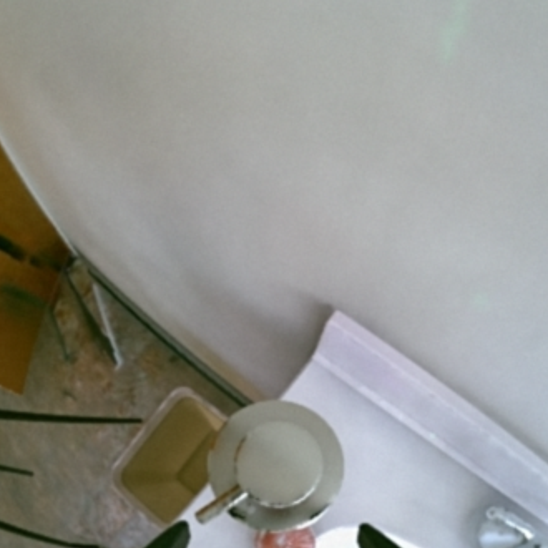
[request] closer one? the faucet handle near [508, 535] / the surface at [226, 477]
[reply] The surface at [226, 477]
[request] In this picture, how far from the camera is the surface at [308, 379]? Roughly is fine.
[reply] 0.29m
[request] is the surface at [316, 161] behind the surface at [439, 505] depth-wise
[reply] No
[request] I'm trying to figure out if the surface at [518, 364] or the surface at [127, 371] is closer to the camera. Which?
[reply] The surface at [518, 364]
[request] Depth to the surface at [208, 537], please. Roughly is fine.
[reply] 0.20m
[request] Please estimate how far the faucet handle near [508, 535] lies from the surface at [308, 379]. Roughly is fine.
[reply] 0.24m
